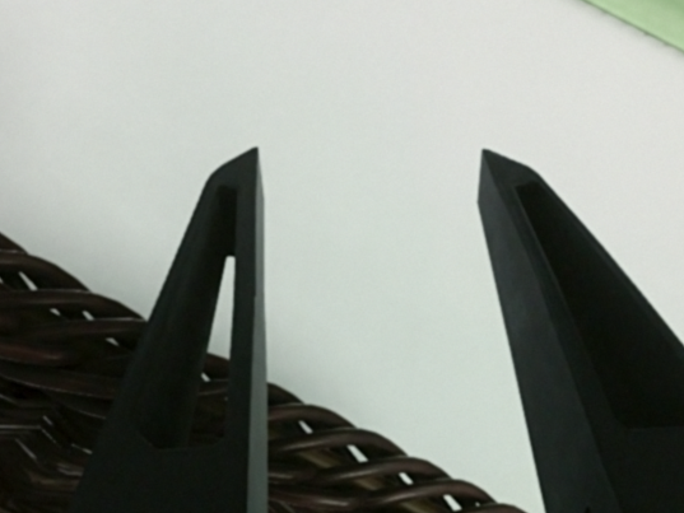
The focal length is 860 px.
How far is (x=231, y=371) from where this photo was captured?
0.086m

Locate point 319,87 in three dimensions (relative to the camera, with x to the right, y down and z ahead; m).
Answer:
(-0.008, -0.057, 0.286)

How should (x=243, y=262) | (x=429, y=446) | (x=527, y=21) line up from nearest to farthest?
1. (x=243, y=262)
2. (x=429, y=446)
3. (x=527, y=21)

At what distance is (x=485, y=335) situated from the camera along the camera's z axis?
0.303 meters

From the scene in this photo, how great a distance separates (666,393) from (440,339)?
0.205 metres

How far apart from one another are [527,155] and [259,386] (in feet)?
0.817

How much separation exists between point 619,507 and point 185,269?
0.175ft

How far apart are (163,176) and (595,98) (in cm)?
18.5

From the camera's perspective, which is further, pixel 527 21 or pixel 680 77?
pixel 680 77

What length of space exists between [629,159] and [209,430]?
0.261 m

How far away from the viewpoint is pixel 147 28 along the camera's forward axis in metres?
0.260

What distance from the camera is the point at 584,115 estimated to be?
343 millimetres

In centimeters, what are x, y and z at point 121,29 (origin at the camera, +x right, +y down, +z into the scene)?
(-6.7, -6.9, 25.6)

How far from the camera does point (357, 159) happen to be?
11.37 inches

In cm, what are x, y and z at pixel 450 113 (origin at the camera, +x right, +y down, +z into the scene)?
(3.9, -5.2, 31.1)

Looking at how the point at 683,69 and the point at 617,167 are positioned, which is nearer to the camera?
the point at 617,167

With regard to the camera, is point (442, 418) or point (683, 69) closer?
point (442, 418)

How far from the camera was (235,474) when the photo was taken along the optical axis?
0.076m

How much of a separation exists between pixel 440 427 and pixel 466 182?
0.284 ft

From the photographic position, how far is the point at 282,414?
0.473 ft

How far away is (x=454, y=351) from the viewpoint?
295 mm

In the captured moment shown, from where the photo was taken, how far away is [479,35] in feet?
1.062

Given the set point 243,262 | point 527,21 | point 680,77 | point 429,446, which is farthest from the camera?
point 680,77
